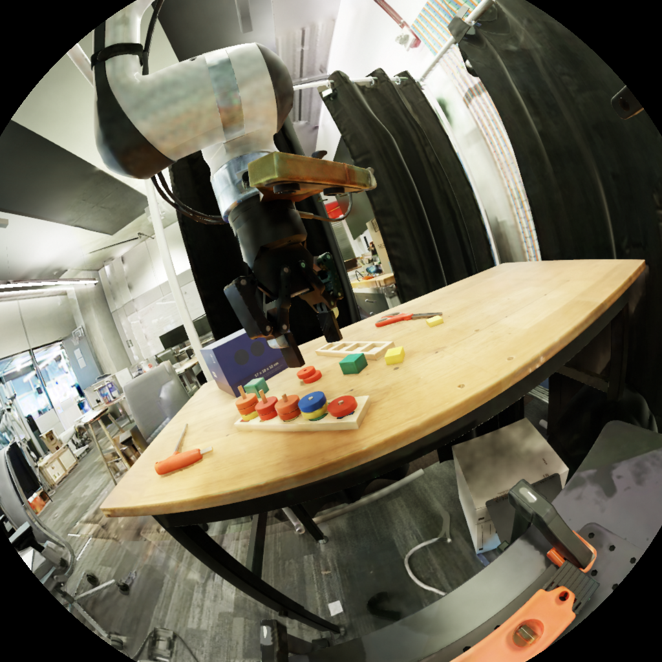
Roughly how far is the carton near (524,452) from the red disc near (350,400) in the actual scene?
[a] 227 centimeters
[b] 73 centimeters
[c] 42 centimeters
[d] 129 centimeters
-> [b] 73 centimeters
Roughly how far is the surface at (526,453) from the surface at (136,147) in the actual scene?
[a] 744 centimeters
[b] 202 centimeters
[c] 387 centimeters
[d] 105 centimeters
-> [d] 105 centimeters
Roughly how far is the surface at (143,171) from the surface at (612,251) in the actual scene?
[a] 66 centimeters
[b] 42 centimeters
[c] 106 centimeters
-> [c] 106 centimeters
